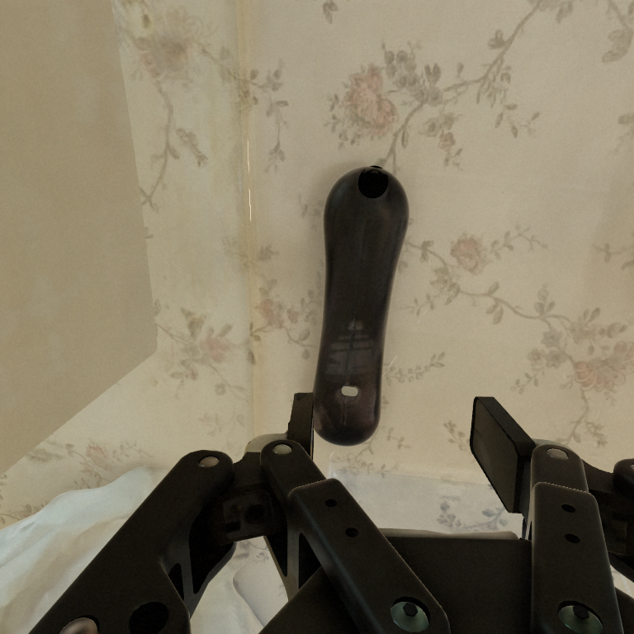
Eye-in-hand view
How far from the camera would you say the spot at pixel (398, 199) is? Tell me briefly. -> About 9.9 in.
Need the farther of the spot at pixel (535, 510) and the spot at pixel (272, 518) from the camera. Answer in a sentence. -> That would be the spot at pixel (272, 518).
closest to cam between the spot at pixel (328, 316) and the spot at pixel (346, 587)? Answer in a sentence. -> That would be the spot at pixel (346, 587).
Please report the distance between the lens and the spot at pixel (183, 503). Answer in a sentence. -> I'd estimate 3.8 in.
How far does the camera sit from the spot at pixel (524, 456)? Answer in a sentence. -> It's 4.9 in away.
